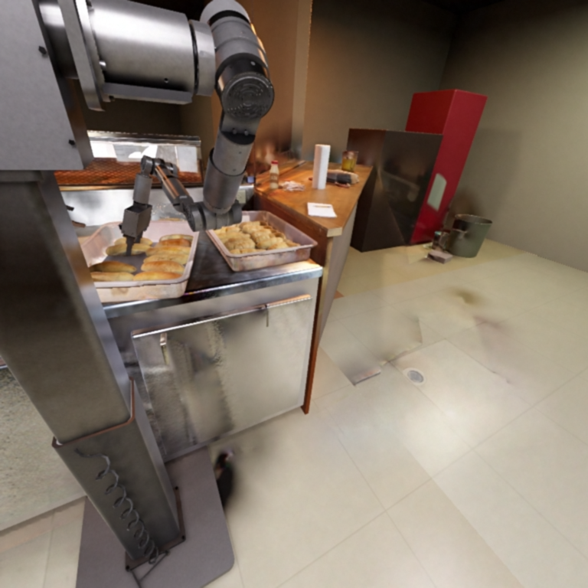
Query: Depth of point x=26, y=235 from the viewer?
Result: Estimated at 39.9 centimetres.
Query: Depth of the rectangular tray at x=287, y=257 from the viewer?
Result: Estimated at 99.2 centimetres.
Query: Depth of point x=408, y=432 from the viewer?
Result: Estimated at 146.0 centimetres.
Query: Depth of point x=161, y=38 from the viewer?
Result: Estimated at 38.0 centimetres.
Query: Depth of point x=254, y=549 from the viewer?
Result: Estimated at 101.6 centimetres.
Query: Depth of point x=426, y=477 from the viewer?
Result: Estimated at 127.0 centimetres.
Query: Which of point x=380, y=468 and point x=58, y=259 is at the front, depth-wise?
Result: Point x=58, y=259 is the nearer one.
